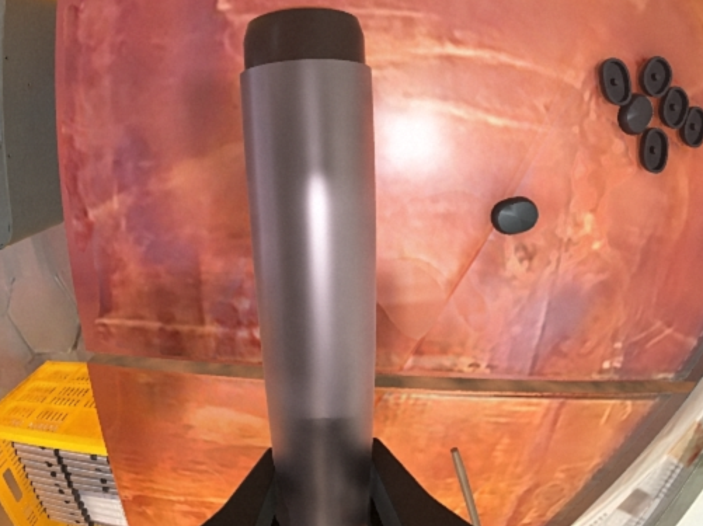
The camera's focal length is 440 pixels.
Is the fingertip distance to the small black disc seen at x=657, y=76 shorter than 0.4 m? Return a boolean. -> true
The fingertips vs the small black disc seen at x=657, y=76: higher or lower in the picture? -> lower
